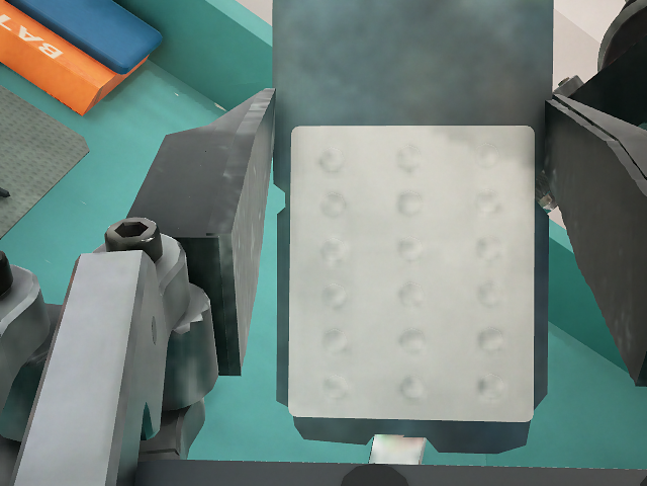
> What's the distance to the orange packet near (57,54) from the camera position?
around 45.0 centimeters
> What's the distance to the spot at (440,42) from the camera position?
around 12.8 centimeters
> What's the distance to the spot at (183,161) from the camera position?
around 9.2 centimeters
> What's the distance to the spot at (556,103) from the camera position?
around 12.3 centimeters
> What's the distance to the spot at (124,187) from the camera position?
around 42.3 centimeters
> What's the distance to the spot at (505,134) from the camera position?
around 12.7 centimeters
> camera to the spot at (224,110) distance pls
around 56.6 centimeters
